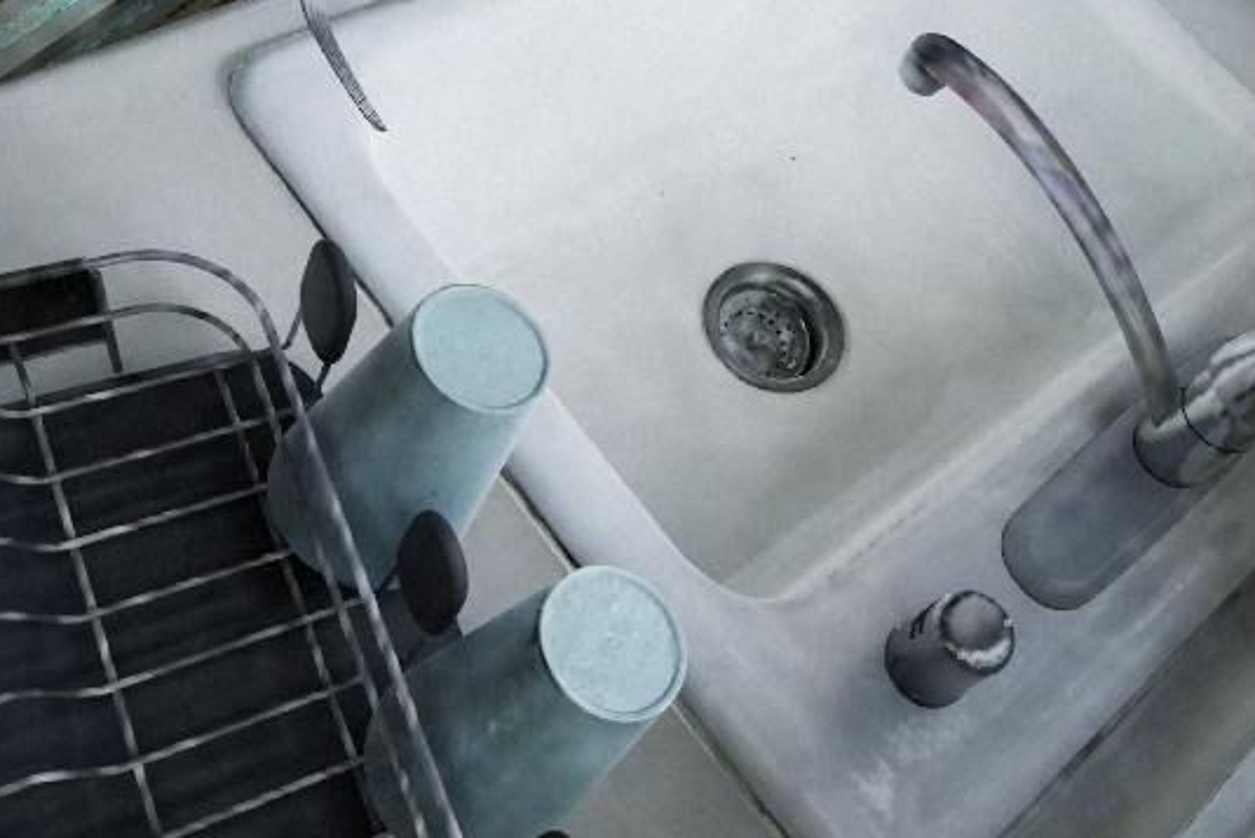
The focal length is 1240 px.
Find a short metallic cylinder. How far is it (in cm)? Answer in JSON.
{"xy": [913, 660], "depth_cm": 58.8}
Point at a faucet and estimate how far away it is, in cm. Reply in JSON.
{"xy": [1124, 512], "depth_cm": 67.4}
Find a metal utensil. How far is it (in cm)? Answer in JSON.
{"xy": [313, 3], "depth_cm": 39.8}
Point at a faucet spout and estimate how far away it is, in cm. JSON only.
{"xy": [918, 69], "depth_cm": 60.6}
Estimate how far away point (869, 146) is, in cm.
104.2
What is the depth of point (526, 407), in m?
0.443
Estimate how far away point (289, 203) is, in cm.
64.7
